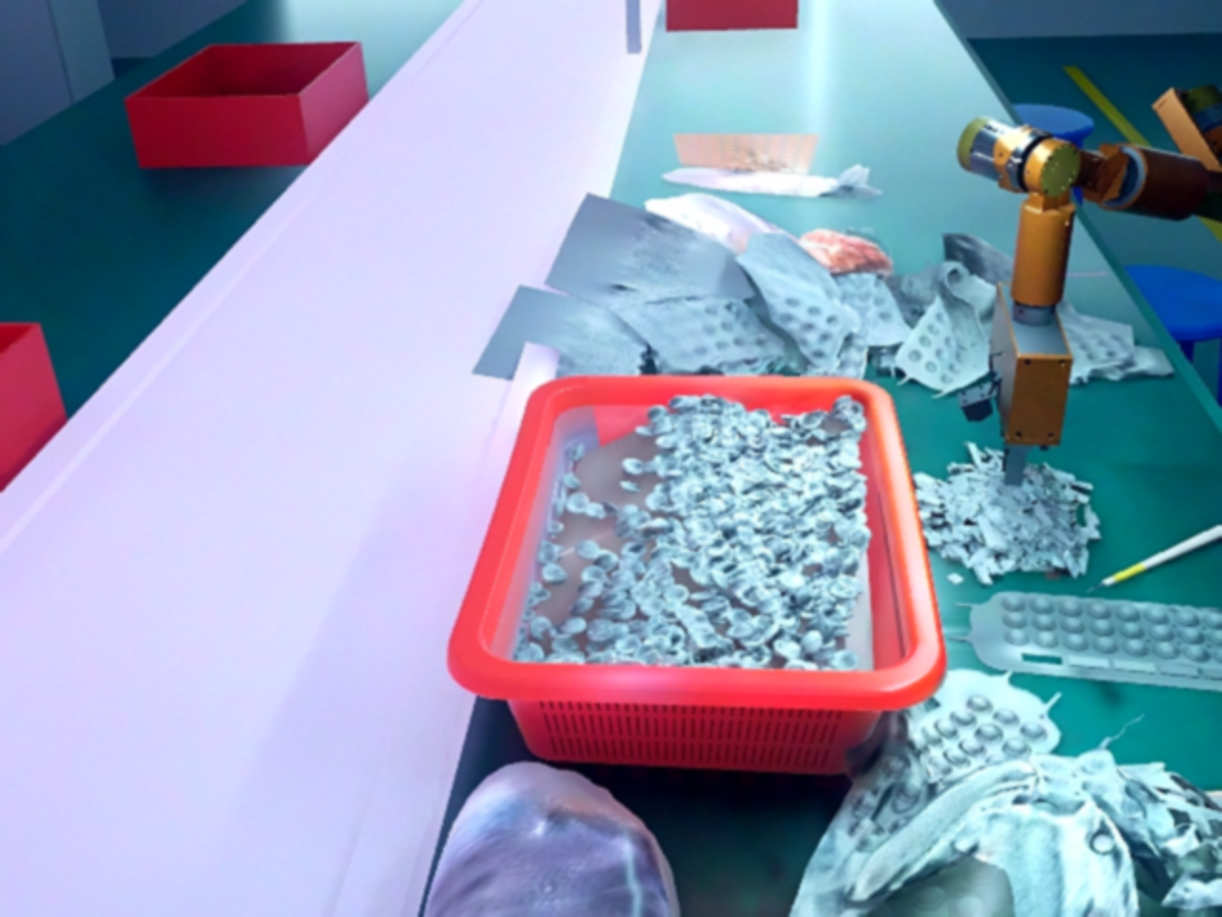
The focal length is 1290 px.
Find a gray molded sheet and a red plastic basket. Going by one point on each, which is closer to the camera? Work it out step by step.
Gray molded sheet: pixel (934, 333), depth ≈ 150.4 cm
Red plastic basket: pixel (711, 719), depth ≈ 89.2 cm
Comparison: 89.2 < 150.4
Closer to the camera: red plastic basket
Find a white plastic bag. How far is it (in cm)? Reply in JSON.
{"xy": [808, 188], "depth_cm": 205.6}
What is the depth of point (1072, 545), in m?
1.166
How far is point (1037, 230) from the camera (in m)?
1.050
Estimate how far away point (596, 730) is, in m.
0.918
